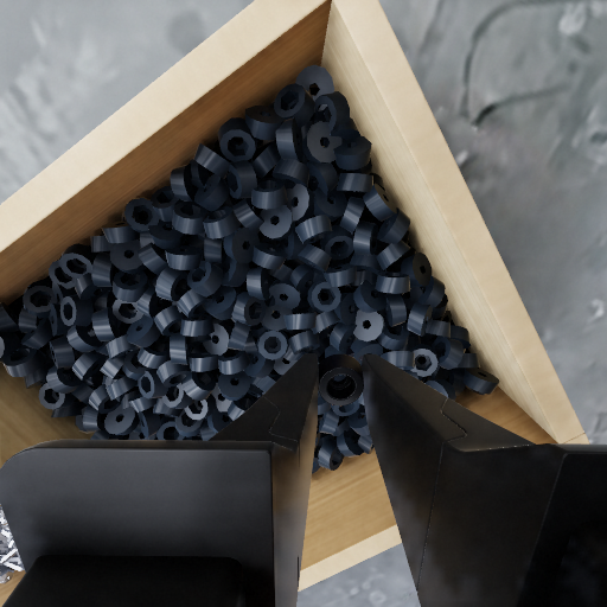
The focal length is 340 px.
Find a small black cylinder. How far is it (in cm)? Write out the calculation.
Pixel: (352, 371)
Edges: (340, 354), (340, 406)
Apparent span = 406 - 354 = 52 px
True span ≈ 1.6 cm
Depth = focal length × true span / apparent span = 340 × 1.6 / 52 = 10.5 cm
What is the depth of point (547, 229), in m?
0.196
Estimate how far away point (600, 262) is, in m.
0.202
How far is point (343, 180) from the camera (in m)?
0.142
